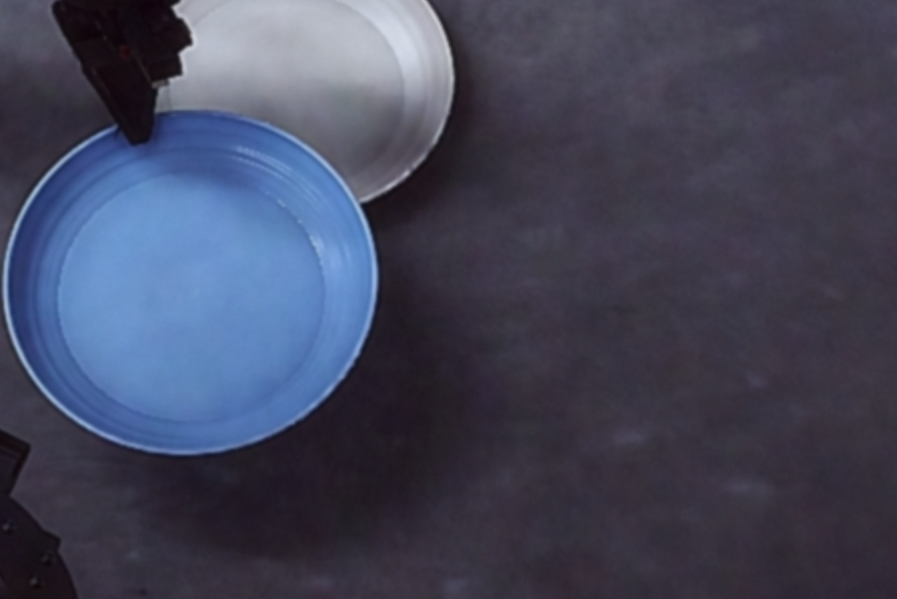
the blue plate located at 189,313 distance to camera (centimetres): 107.0
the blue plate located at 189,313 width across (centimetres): 20.0
